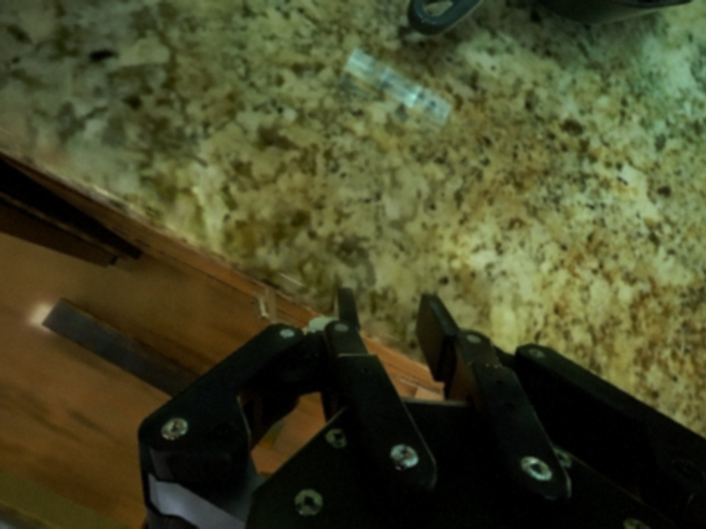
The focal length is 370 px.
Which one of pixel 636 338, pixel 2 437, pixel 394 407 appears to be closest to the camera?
pixel 394 407

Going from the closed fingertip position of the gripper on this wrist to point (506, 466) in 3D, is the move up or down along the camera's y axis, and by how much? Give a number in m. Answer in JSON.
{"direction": "down", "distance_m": 0.018}

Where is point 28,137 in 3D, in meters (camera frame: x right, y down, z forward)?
(-0.158, -0.062, 0.163)

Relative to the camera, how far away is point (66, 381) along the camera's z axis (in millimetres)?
884

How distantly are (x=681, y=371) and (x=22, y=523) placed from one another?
37.8cm

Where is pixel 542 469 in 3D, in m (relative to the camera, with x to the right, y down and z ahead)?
(0.036, 0.039, 0.074)

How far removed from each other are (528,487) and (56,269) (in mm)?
1185

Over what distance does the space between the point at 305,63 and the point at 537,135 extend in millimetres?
155

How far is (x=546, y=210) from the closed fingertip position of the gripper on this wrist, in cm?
13.8

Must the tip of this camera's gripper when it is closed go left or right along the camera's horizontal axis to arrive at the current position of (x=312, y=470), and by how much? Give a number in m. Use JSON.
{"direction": "left", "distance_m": 0.022}

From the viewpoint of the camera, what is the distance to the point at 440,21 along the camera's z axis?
0.660 feet

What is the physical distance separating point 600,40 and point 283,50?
0.749ft

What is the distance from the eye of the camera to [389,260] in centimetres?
20.7

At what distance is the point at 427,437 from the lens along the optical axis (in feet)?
0.284

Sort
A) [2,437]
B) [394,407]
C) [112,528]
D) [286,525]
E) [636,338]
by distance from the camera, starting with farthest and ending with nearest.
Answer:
[2,437], [636,338], [112,528], [394,407], [286,525]

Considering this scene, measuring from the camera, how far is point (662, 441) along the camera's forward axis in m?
0.093

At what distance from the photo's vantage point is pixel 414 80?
0.753ft

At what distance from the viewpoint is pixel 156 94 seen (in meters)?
0.183

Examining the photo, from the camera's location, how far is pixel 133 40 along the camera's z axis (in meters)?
0.184

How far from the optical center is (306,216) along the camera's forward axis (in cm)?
19.7

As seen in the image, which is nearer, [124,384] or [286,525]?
[286,525]

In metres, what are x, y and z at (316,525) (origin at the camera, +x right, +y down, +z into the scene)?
(-0.007, 0.045, 0.063)

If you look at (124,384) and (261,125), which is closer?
(261,125)

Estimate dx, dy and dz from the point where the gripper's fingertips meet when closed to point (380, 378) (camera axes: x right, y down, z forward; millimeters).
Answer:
(-7, 8, -80)

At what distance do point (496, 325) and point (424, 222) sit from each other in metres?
0.072

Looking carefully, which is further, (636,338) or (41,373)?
(41,373)

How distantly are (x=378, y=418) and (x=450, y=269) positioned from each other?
0.149 m
